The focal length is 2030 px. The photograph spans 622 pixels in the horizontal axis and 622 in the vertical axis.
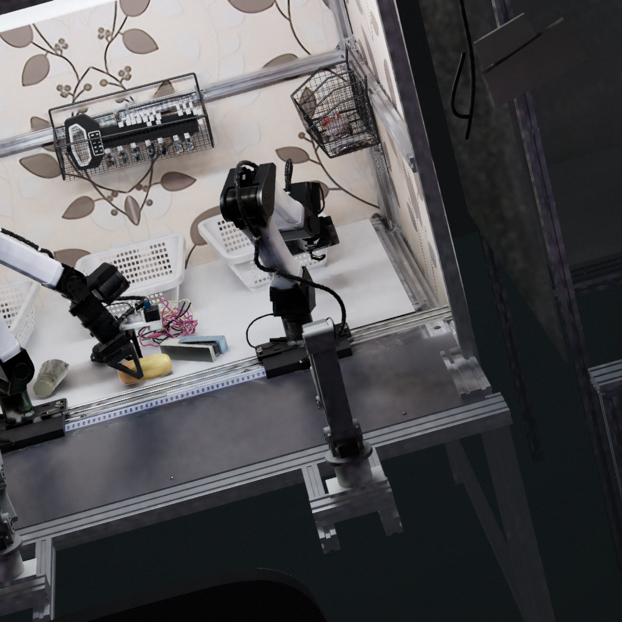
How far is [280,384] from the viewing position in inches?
160.30

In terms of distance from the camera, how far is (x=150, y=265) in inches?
194.26

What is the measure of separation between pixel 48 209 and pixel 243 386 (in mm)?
981

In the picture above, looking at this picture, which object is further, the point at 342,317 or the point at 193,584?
the point at 342,317

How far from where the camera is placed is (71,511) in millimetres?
3756

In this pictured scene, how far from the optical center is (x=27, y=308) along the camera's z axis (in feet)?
15.109

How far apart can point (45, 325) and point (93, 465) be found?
0.909m

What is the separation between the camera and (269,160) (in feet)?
16.025

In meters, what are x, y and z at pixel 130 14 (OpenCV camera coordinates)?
(-0.421, -0.692, 4.735)

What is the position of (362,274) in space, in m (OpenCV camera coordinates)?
(0.117, -0.081, 4.553)

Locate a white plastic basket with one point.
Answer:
(242, 268)

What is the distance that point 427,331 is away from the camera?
13.575 ft

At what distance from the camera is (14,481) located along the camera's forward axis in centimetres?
395.2

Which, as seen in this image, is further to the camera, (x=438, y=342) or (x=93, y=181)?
(x=93, y=181)

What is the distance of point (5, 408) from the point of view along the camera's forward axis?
13.642 feet

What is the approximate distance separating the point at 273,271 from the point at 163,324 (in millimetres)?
412

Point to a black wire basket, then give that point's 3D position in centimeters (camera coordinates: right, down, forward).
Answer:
[200,96], at (-25.9, -50.2, 473.8)

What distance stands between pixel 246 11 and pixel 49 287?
38.29 inches

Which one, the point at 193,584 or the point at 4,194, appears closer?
the point at 193,584
